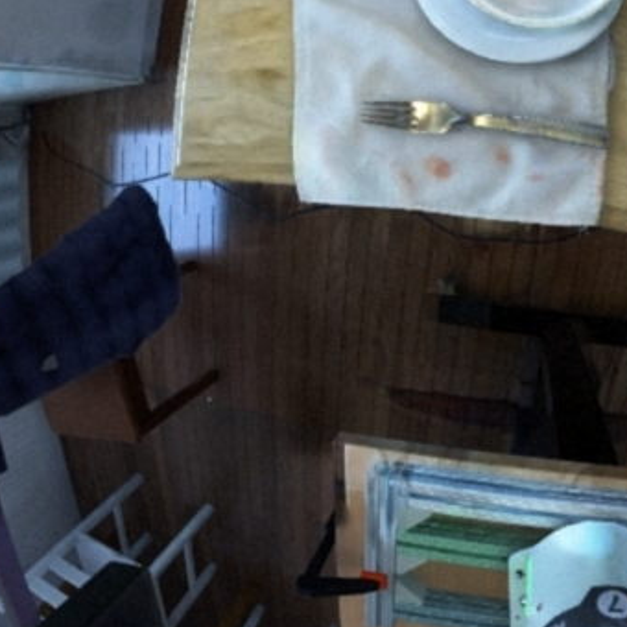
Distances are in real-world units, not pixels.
### Could you work out the distance between the spot at 375,367 and the spot at 565,447? A rough figure will do.
0.92 meters

### What's the 3D distance the silver fork near 574,131 to the spot at 26,325? A rough figure will do.
0.80 meters

### i need the depth for the silver fork near 574,131
A rough figure will do.
0.34 meters

### Kindly provide the distance between the spot at 598,347 and the spot at 242,23. A rough figure will do.
1.20 meters

### distance from camera to the spot at 375,367? A rough figure will do.
1.47 meters

